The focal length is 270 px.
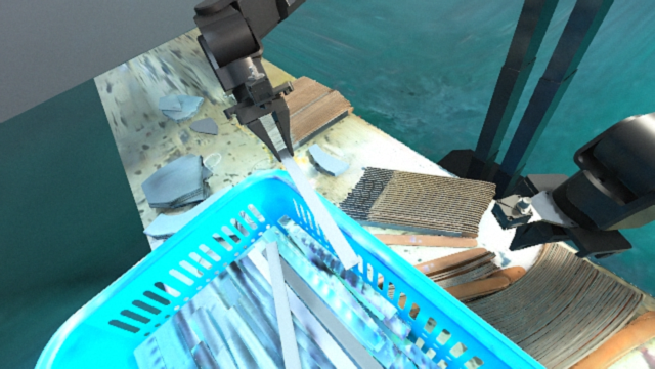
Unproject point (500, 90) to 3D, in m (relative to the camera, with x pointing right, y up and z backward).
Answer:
(0.479, 0.258, -0.752)

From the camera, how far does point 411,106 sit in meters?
2.106

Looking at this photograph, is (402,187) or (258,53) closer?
(258,53)

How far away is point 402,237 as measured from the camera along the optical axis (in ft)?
1.696

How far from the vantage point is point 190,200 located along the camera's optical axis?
2.130ft

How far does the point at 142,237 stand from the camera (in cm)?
185.4

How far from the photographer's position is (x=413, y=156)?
0.633 m

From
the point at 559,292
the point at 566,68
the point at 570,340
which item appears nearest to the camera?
the point at 570,340

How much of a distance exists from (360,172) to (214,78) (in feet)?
2.536

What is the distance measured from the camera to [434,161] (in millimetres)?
1748

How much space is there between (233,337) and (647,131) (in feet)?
1.616

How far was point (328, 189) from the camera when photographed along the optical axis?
2.054 ft

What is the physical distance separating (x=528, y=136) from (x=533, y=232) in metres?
0.587

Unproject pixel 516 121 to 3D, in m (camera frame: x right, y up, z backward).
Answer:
(1.254, 0.418, -1.811)

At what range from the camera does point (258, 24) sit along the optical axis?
1.473ft

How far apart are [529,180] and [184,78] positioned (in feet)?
3.995

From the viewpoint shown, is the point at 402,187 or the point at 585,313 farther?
the point at 402,187
